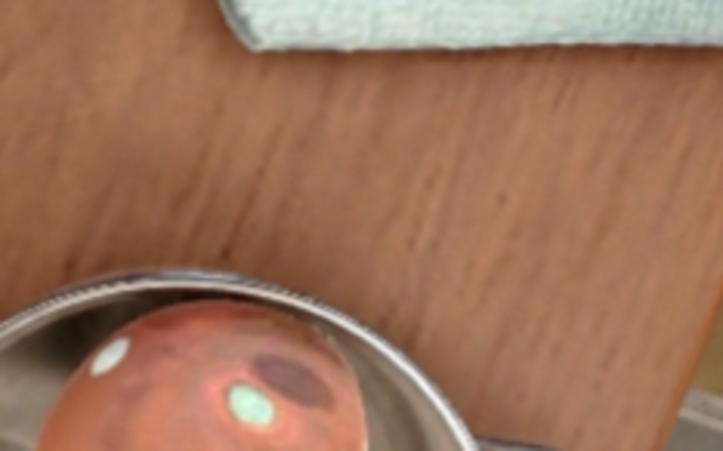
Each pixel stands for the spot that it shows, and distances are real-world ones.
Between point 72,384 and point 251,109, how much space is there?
55mm

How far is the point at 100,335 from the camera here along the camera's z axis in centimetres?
21.8

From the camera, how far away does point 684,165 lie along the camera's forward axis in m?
0.23

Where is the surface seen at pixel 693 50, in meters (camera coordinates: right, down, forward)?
(0.054, -0.029, 0.227)

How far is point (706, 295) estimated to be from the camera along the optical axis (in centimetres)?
23.6

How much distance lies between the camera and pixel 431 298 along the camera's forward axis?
22.8cm

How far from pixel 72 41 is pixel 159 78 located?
1.5 centimetres

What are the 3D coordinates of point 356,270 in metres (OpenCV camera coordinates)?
(-0.001, 0.008, 0.224)

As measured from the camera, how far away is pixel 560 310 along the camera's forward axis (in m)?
0.23

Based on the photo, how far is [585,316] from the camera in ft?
0.76

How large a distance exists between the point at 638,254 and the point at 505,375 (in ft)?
0.10

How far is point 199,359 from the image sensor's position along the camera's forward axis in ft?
0.60

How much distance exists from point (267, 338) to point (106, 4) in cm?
6.2

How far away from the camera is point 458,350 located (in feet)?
0.76

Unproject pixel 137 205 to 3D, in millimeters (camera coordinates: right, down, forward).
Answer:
(-37, -3, 216)

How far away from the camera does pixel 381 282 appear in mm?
226
